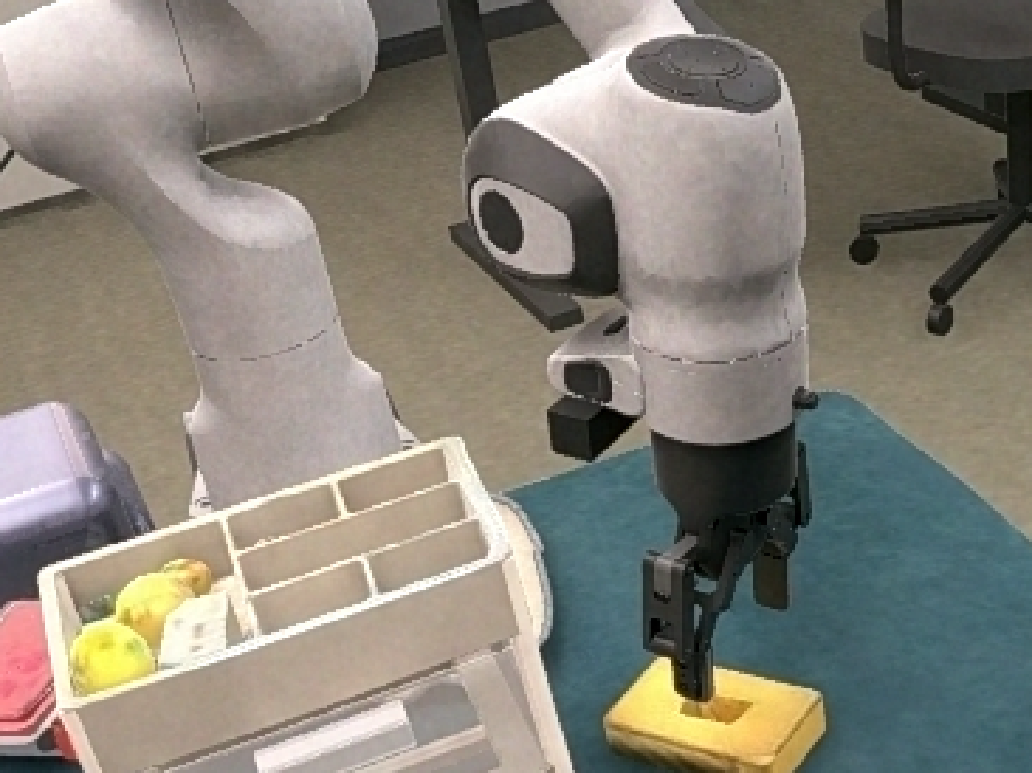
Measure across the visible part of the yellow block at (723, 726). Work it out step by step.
True span ~ 11.9 cm
Edges: (617, 700), (808, 748)
Span in the image = sqrt((808 - 617)**2 + (748 - 700)**2) = 197 px
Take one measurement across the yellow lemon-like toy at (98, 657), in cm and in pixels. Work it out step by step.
True span ~ 3.1 cm
Edges: (70, 667), (143, 643)
Span in the image = sqrt((143 - 70)**2 + (667 - 643)**2) = 77 px
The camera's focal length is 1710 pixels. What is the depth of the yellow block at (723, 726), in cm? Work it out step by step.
Distance from the camera = focal length * true span / span in the image = 1710 * 11.9 / 197 = 103.3 cm
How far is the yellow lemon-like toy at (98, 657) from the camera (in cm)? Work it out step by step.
Distance from the camera = focal length * true span / span in the image = 1710 * 3.1 / 77 = 68.8 cm
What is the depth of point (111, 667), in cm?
71.0
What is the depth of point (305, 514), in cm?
83.6
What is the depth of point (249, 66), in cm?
110.5
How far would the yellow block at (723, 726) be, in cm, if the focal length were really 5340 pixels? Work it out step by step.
Distance from the camera = focal length * true span / span in the image = 5340 * 11.9 / 197 = 322.6 cm
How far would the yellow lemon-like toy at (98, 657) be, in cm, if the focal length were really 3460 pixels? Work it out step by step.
Distance from the camera = focal length * true span / span in the image = 3460 * 3.1 / 77 = 139.3 cm
